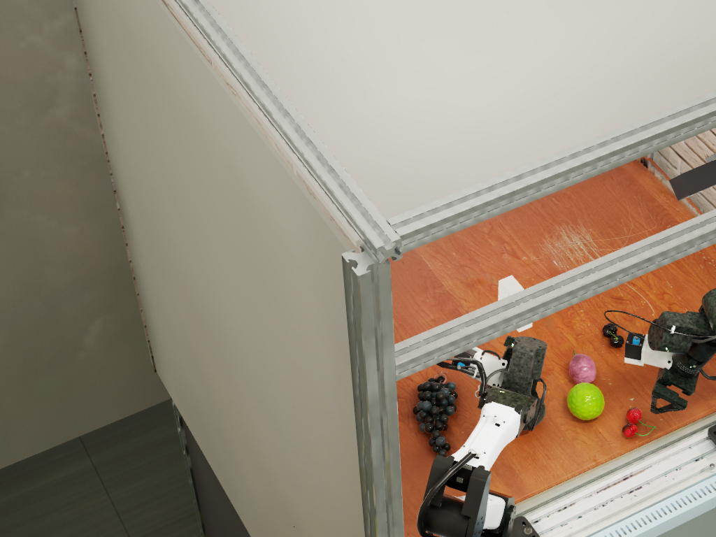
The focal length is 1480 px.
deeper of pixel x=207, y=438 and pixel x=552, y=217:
Pixel x=552, y=217.
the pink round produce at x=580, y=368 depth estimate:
291 cm.
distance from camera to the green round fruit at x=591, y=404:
283 cm.
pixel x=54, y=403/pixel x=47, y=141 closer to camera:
Pixel x=47, y=141.
